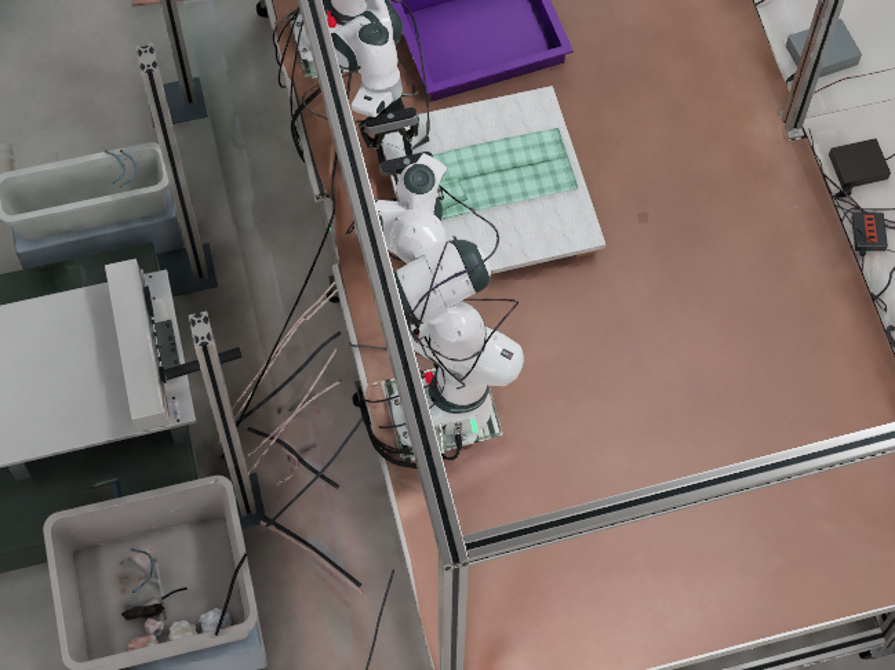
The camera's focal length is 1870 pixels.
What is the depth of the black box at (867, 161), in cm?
460.3
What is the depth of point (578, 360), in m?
4.326
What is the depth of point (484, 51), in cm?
473.8
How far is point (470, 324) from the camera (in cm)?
366.7
